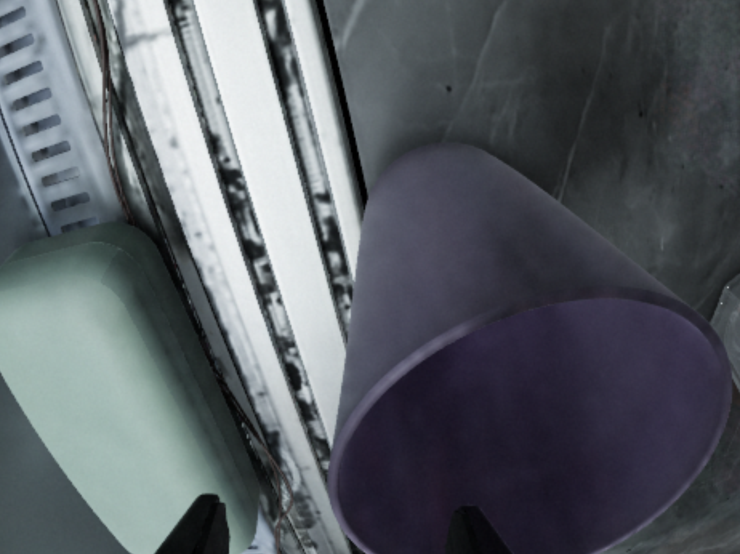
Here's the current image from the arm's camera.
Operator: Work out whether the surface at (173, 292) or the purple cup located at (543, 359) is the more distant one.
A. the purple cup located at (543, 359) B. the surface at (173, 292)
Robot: B
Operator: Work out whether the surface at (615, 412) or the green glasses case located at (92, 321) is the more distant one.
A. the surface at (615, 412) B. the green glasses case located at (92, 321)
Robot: B
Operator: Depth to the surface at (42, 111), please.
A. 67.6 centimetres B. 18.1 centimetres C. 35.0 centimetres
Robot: B
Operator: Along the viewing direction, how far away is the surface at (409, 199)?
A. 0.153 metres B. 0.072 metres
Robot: A
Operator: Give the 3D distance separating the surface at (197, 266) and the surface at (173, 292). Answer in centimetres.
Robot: 1.6 centimetres
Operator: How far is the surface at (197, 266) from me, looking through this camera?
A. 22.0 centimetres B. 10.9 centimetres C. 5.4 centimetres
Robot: A
